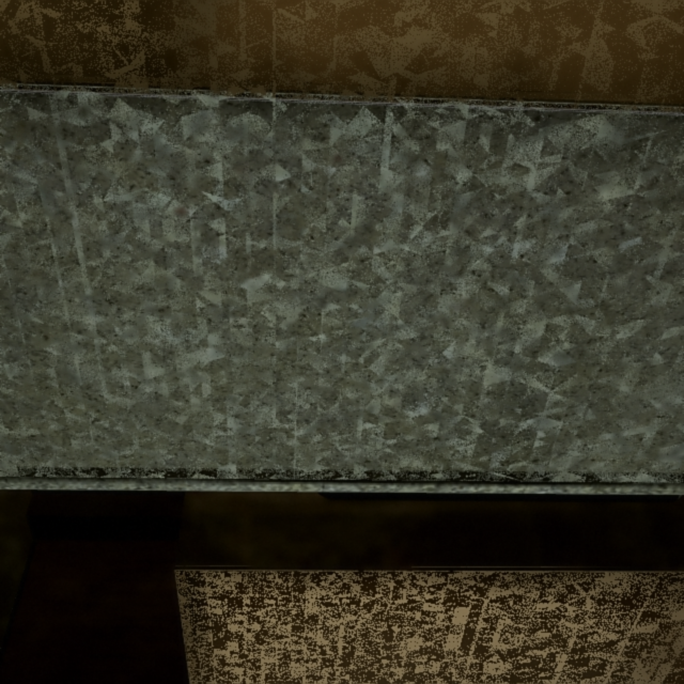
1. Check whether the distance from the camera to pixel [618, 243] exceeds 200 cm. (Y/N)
N.
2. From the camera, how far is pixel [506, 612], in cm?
150
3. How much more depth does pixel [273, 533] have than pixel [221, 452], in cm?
22
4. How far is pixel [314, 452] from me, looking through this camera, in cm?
124
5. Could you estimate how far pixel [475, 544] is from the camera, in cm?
146
